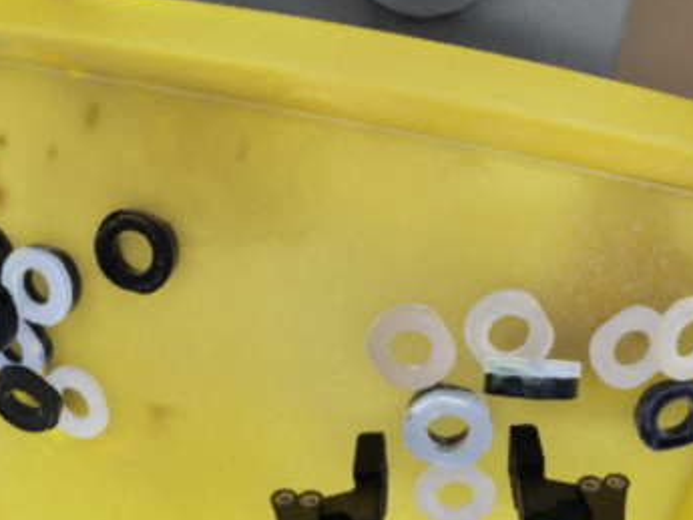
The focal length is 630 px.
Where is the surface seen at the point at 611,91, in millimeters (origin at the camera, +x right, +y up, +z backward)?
(64, 40, -138)

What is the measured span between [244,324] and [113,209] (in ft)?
0.179

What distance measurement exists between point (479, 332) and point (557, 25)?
1.735 feet

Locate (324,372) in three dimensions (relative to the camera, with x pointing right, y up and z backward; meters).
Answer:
(-0.007, -0.035, -0.196)

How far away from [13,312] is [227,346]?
7.4cm

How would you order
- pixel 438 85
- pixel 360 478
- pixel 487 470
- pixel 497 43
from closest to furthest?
pixel 438 85 < pixel 360 478 < pixel 487 470 < pixel 497 43

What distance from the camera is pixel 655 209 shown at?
0.560ft

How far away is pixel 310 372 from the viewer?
19.6 centimetres

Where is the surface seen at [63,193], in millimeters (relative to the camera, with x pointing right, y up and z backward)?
(-93, 19, -191)

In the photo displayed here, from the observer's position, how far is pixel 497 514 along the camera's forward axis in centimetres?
20.3

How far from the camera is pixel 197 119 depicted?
0.180 meters

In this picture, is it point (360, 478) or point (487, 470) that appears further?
point (487, 470)

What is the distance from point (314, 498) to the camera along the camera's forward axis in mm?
157

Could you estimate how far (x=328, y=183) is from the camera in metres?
0.180

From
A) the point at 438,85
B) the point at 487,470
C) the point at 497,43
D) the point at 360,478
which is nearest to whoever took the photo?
the point at 438,85

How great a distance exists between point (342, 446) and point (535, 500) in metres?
0.072

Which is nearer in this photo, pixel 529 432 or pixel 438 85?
pixel 438 85

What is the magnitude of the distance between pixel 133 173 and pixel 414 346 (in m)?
0.101

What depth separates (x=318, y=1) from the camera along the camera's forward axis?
24.57 inches

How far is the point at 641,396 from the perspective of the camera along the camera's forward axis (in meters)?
0.185

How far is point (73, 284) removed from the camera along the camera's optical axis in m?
0.193

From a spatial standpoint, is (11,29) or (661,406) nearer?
(11,29)

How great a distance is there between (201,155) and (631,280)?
135 millimetres
